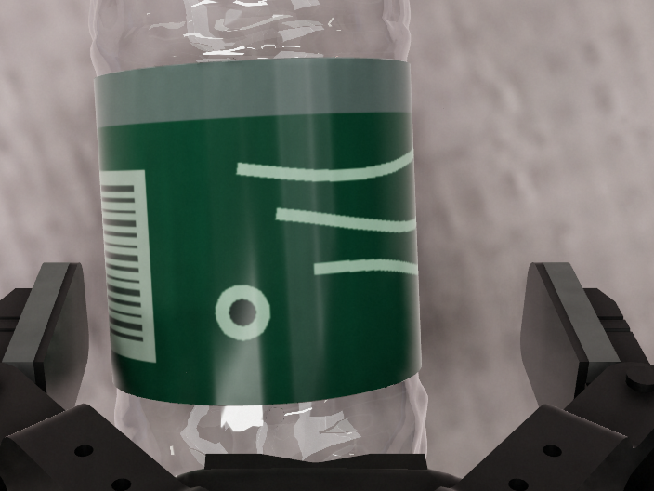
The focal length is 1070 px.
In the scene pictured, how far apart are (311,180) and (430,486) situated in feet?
0.183

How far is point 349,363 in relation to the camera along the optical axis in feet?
0.595

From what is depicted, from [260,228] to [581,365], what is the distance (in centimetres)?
5.6

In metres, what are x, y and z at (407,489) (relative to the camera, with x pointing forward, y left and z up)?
(0.144, -0.011, -0.033)

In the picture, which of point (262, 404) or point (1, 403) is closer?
point (1, 403)

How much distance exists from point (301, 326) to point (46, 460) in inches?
2.09

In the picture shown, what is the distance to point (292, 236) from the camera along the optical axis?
176 mm

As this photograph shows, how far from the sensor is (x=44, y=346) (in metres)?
0.173

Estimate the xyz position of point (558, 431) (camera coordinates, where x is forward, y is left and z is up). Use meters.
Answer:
(0.146, -0.031, -0.025)

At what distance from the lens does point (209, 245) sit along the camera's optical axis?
0.577ft

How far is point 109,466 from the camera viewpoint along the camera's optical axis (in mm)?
137

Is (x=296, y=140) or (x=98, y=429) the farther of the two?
(x=296, y=140)

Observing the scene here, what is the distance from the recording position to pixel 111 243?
7.48 inches

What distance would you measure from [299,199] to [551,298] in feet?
0.162

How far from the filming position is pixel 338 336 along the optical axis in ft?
0.591

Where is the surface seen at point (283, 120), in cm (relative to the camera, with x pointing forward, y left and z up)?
(17.4, 0.7, 2.0)

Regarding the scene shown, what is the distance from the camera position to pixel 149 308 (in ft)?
0.599

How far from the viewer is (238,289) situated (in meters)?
0.176

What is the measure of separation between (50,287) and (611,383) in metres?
0.097

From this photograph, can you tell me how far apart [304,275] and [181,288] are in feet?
0.068
